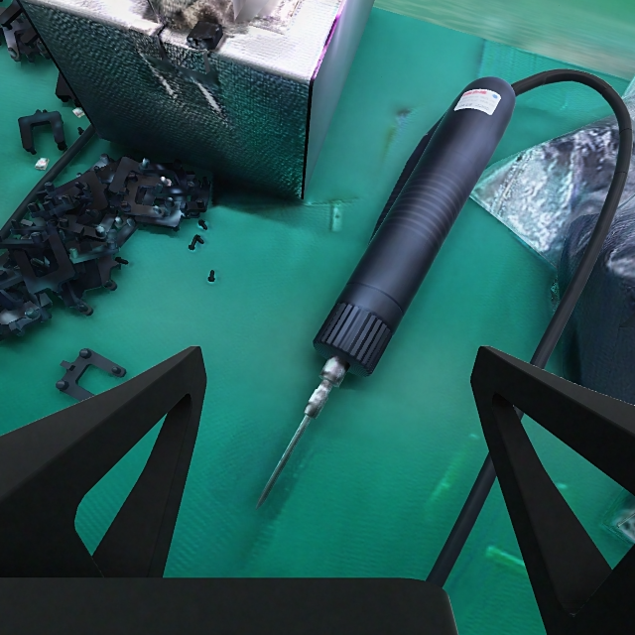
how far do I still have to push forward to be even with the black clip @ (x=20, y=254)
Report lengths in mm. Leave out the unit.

78

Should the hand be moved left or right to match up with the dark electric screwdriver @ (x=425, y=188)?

right

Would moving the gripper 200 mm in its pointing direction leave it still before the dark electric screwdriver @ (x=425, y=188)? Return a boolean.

false

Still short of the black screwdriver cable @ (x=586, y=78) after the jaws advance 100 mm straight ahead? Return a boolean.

true

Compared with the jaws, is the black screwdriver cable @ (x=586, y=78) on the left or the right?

right

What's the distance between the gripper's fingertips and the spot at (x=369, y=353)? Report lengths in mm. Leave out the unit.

58

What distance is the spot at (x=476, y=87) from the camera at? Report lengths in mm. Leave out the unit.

223

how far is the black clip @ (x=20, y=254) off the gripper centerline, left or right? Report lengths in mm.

left: 147

